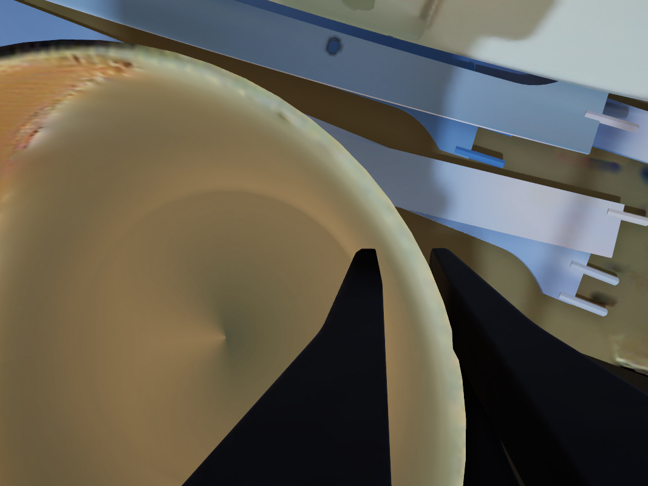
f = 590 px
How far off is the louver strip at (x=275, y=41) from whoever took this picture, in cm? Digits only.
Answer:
30.7
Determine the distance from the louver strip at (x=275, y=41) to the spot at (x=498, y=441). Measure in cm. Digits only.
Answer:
26.0
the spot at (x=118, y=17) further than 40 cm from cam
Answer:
Nope
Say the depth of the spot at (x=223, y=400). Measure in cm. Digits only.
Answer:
21.3
